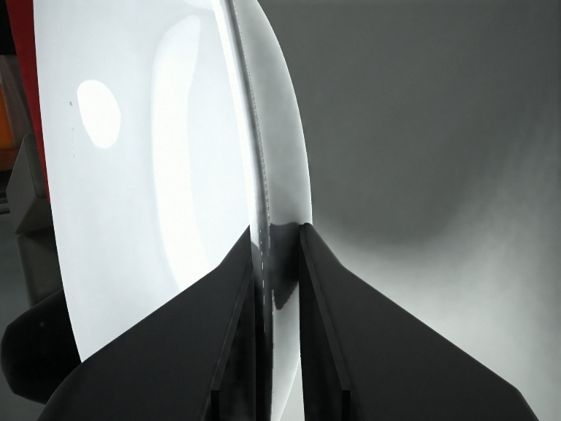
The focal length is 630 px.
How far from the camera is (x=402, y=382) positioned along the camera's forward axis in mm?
78

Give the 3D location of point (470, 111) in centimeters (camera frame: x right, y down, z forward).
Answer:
(6.7, -3.5, 22.2)

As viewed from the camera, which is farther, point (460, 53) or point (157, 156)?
point (157, 156)

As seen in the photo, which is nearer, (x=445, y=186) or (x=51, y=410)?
(x=51, y=410)

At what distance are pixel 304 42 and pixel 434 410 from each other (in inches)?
10.00

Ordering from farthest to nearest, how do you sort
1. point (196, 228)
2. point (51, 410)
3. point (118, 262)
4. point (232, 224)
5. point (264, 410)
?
point (118, 262), point (196, 228), point (232, 224), point (264, 410), point (51, 410)

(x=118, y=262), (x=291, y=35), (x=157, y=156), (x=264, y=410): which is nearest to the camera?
(x=264, y=410)

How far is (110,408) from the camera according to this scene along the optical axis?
0.240 ft

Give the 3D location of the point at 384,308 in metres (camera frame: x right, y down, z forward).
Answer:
(0.016, 0.015, 0.099)

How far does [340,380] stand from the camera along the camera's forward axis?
8.0 centimetres

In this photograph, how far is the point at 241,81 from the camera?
104mm

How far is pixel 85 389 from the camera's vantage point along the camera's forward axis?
0.253ft

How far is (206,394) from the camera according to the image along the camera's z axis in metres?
0.076

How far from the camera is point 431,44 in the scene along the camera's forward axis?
23.3cm

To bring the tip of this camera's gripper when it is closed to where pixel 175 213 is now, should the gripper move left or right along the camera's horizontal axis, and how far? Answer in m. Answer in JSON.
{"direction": "left", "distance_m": 0.042}

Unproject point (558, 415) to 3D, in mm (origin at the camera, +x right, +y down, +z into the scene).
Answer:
(94, 69, 213)

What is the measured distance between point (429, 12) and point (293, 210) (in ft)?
0.417

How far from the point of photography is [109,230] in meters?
0.283

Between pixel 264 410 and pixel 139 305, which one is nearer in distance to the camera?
pixel 264 410

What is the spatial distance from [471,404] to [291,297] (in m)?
0.072

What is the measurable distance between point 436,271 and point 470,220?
31mm

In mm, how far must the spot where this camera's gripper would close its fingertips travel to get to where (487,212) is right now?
107

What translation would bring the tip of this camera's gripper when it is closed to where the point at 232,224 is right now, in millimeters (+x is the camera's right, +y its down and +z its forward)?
(-16, -4, 56)

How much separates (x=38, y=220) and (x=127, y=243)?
1.815 meters

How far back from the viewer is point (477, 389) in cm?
7.7

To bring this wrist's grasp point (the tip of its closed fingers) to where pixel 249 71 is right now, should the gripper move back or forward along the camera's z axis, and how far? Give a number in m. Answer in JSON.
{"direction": "back", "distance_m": 0.026}

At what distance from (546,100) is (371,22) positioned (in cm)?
9.0
